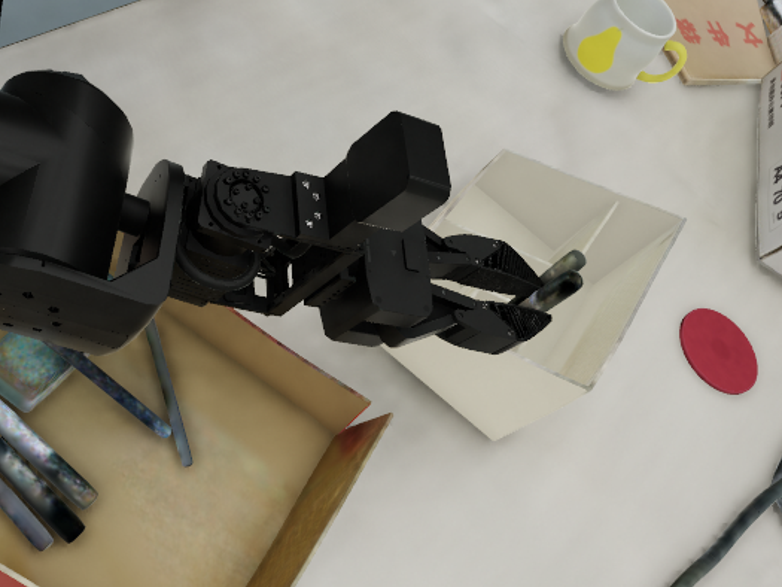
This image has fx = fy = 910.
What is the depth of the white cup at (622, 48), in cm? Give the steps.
True size ≈ 11.7 cm
Endpoints: (589, 80), (668, 6)
Apparent size = √((668 - 589)² + (80 - 6)²) = 108 px
Depth = focal length · true size / apparent size = 910 · 11.7 / 108 = 98.6 cm
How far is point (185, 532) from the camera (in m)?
0.602
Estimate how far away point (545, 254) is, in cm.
86.3
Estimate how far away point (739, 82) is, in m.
1.146
